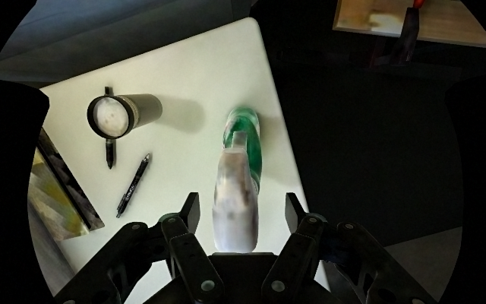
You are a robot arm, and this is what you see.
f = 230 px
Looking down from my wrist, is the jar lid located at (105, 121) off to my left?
yes
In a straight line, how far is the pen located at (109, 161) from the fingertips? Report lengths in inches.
roughly 12.5 in
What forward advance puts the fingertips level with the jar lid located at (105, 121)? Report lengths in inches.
roughly 4.5 in
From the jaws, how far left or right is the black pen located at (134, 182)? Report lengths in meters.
left: 0.193 m
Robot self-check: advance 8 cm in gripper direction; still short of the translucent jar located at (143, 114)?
yes
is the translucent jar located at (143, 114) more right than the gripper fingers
no
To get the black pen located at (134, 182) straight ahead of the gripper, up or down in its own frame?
down
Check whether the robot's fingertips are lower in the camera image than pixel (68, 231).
no
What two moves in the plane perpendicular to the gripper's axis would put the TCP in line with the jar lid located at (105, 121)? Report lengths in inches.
left: 6.6 in and up: 1.9 in
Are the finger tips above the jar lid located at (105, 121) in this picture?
no
